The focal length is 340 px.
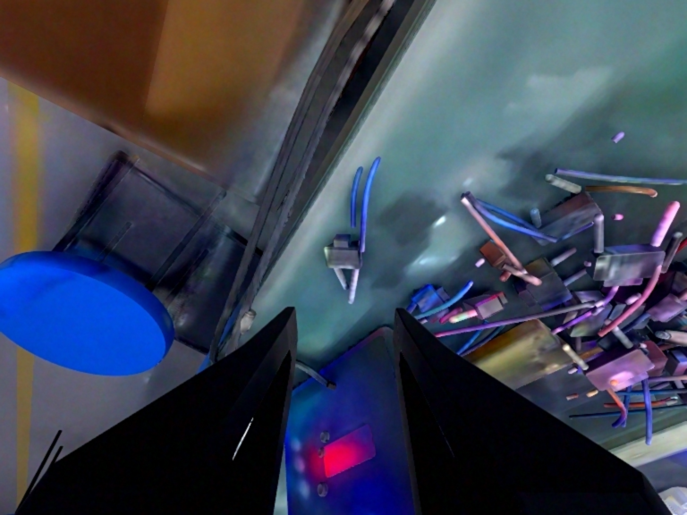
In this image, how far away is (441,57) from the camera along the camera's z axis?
11.7 cm

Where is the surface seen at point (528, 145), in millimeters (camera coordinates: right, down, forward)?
(74, -45, 135)

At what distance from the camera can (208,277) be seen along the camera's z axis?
118.4 cm

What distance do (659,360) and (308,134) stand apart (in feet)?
1.266

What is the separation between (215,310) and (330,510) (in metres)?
1.209

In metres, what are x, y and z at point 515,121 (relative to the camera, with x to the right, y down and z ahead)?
(0.066, -0.052, 0.130)

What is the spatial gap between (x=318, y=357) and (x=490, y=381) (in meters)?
0.171

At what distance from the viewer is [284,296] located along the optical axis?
190mm

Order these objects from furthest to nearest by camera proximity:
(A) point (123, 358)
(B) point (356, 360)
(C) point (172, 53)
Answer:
(A) point (123, 358), (C) point (172, 53), (B) point (356, 360)

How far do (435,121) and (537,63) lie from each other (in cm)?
3.8

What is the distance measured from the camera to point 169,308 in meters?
1.286

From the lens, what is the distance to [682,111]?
0.415 feet

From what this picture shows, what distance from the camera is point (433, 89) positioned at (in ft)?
0.404

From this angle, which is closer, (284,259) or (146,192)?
(284,259)

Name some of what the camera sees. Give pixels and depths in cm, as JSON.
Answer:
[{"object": "cable", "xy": [298, 119], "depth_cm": 13.0}, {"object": "wired plug", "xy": [348, 249], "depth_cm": 16.0}, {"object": "thin grey cord", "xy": [246, 321], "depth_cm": 15.6}]

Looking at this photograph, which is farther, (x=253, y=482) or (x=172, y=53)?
(x=172, y=53)

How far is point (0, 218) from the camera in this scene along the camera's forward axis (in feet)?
3.460

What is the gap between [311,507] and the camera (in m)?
0.193
